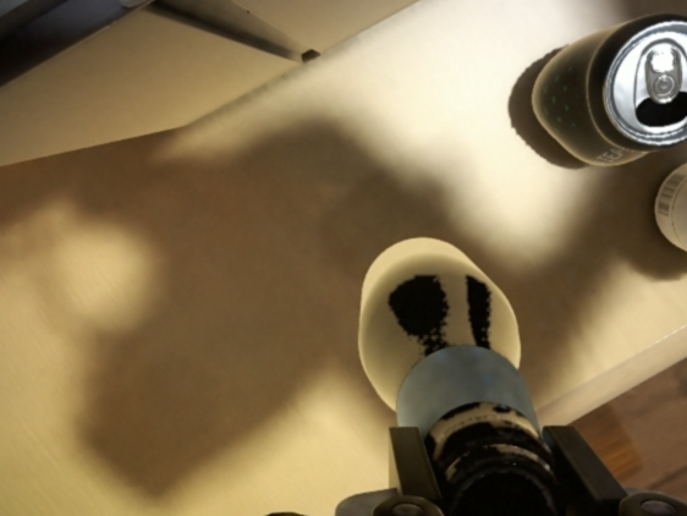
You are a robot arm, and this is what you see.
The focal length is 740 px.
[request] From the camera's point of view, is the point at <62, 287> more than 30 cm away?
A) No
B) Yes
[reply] B
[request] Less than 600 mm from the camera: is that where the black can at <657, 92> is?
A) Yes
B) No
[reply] A
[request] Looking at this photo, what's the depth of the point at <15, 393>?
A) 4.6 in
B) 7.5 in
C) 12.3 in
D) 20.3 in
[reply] D
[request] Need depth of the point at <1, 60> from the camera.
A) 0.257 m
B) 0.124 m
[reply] B
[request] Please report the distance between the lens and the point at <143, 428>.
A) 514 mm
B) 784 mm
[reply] A
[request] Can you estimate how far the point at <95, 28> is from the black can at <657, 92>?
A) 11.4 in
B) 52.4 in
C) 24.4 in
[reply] A
